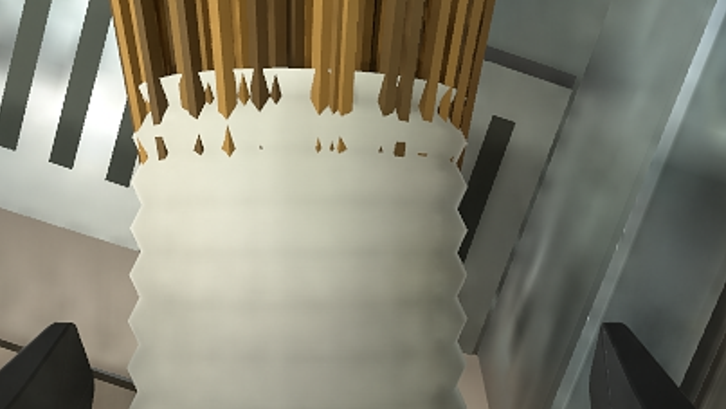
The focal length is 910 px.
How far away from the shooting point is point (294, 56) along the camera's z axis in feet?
0.347

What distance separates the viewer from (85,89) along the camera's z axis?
0.631 feet

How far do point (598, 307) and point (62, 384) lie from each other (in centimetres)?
7.8

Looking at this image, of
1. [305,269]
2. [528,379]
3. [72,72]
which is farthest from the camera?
[72,72]

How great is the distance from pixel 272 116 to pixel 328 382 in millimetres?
31

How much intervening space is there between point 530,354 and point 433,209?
60mm

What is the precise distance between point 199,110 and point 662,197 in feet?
0.227

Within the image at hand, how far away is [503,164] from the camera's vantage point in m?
0.193

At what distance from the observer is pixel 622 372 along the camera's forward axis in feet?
0.367

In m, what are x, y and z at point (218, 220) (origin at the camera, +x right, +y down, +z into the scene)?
(-0.016, 0.002, 0.105)

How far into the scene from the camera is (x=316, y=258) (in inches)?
4.13

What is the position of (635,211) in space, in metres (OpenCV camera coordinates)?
(0.041, 0.001, 0.135)

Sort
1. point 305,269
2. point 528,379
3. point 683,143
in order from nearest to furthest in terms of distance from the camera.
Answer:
point 305,269 < point 683,143 < point 528,379

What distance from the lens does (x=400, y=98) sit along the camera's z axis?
10.8cm

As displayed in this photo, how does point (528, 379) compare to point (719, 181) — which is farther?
point (528, 379)

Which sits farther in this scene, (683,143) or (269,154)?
(683,143)

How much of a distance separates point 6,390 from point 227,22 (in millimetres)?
50

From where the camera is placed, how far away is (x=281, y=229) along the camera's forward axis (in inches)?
4.09

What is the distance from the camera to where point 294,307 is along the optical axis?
4.12 inches

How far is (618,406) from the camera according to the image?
11.4cm

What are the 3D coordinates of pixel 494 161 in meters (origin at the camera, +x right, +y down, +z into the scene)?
(0.028, -0.009, 0.193)

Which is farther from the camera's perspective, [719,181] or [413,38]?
[719,181]

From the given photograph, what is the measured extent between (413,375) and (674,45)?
0.067 metres
